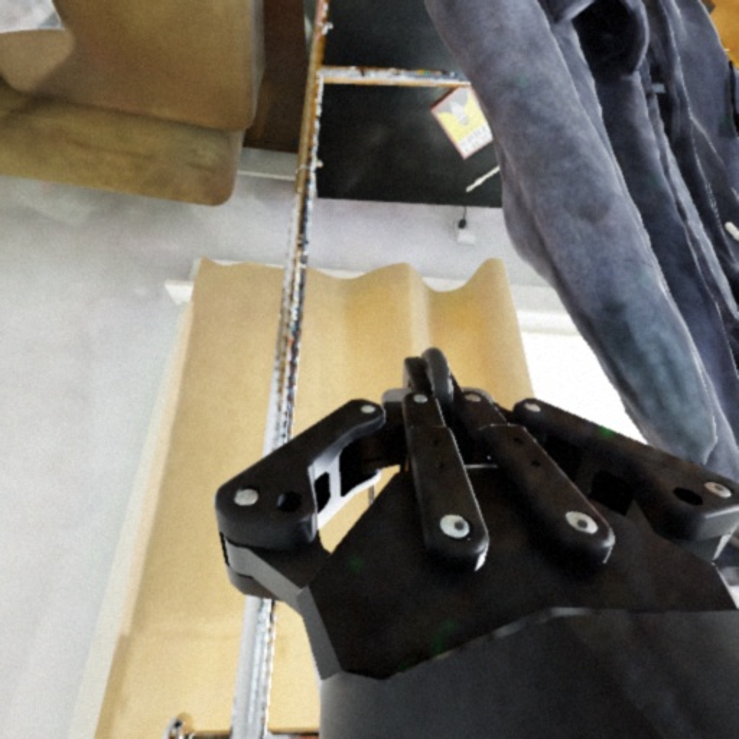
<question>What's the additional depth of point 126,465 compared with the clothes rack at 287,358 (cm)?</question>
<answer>64.8 cm</answer>
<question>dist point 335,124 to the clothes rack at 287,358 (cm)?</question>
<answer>97.2 cm</answer>
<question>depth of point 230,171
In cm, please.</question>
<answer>110.5 cm</answer>
